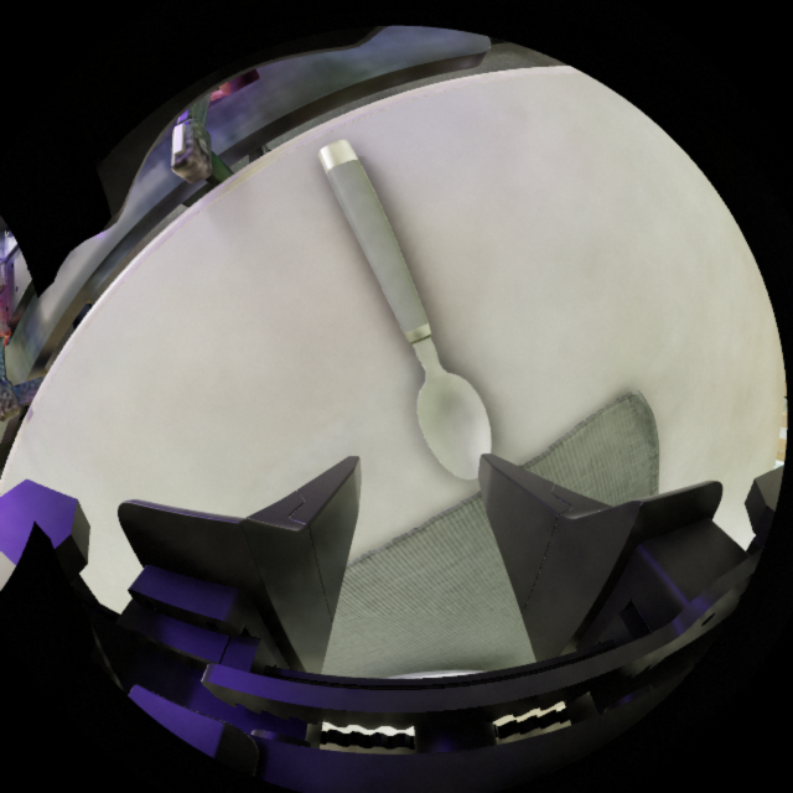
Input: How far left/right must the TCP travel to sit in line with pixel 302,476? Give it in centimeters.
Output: Left: 5.4 centimeters
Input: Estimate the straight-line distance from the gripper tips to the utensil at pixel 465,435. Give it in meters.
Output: About 0.040 meters
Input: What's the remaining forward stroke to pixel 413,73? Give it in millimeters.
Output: About 79 millimeters
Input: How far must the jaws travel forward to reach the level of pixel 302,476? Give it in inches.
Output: About 1.2 inches
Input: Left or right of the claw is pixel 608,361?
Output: Right
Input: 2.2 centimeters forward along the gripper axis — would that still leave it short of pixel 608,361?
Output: Yes
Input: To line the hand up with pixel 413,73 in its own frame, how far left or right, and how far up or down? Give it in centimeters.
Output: Right: 0.2 centimeters, up: 21.6 centimeters
